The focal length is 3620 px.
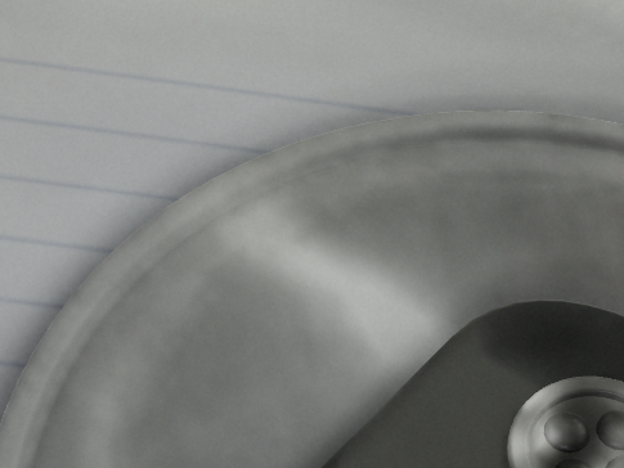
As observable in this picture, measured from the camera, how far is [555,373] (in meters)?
0.402

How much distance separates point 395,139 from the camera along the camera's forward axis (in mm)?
442

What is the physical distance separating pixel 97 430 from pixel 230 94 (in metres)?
0.060

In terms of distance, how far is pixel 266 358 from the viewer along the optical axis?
414 mm

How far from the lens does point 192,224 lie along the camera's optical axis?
1.417 ft

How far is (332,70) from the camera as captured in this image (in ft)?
1.494

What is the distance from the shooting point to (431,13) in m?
0.462

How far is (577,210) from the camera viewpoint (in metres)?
0.432

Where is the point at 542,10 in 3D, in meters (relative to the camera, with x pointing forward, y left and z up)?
(0.465, -0.029, 0.029)

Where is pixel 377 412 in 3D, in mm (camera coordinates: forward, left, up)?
(398, -7, -20)

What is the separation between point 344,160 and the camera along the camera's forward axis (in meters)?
0.440

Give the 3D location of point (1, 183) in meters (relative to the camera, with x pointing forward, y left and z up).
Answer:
(0.440, 0.038, 0.006)

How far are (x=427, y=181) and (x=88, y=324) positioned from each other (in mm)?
45

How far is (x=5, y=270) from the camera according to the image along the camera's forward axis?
17.03 inches
